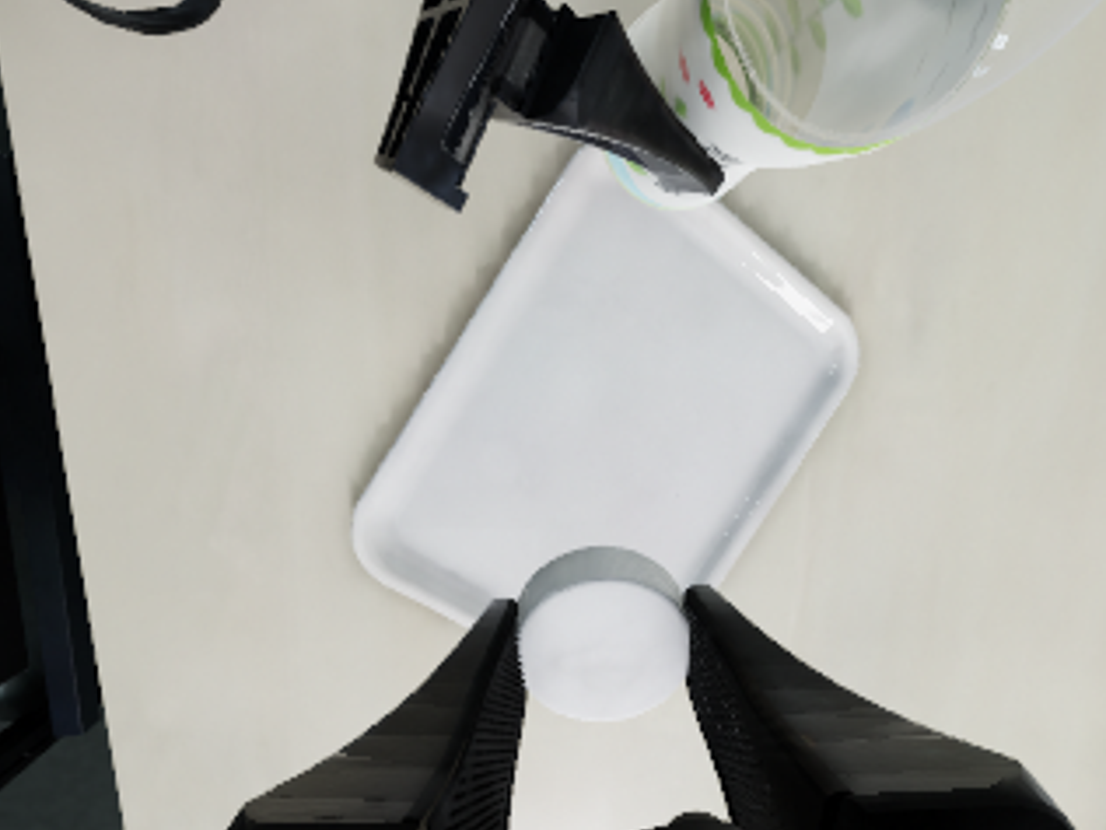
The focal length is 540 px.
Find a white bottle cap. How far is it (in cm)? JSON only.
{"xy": [603, 621], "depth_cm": 11.3}
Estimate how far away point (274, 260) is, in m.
0.25
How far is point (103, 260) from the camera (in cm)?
24.1
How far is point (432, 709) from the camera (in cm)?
8.0
